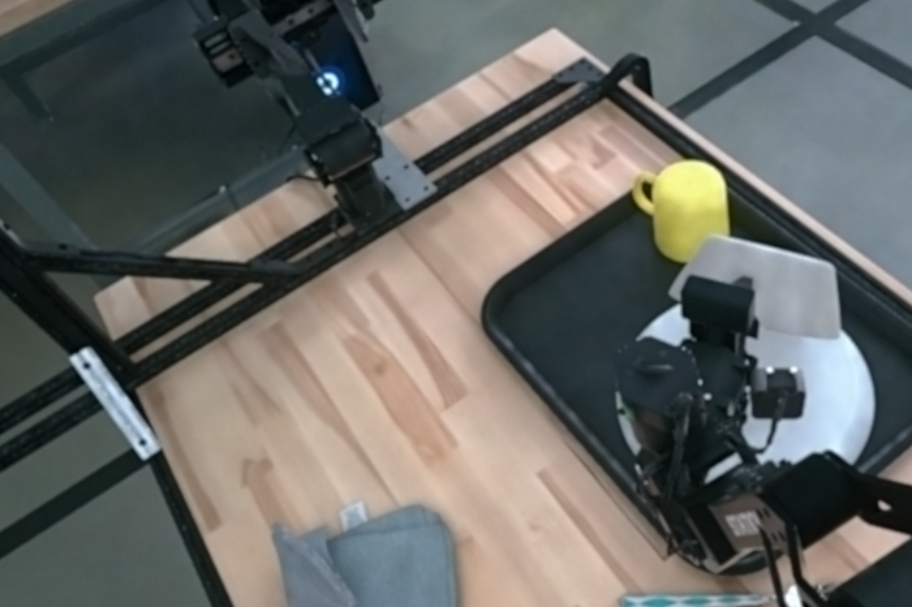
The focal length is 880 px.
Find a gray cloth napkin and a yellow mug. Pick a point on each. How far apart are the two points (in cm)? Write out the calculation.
Gray cloth napkin: pixel (358, 575), depth ≈ 86.6 cm
Yellow mug: pixel (675, 201), depth ≈ 96.9 cm
Difference in the image plane ≈ 50.2 cm
Depth difference = 96.9 − 86.6 = 10.3 cm
Straight-line distance = √(difference in the image plane² + depth difference²) = √(50.2² + 10.3²) = 51.2 cm
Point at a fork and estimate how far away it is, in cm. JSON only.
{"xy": [636, 602], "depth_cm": 80.2}
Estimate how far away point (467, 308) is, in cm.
105.0
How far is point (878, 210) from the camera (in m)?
2.09
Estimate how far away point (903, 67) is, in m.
2.36
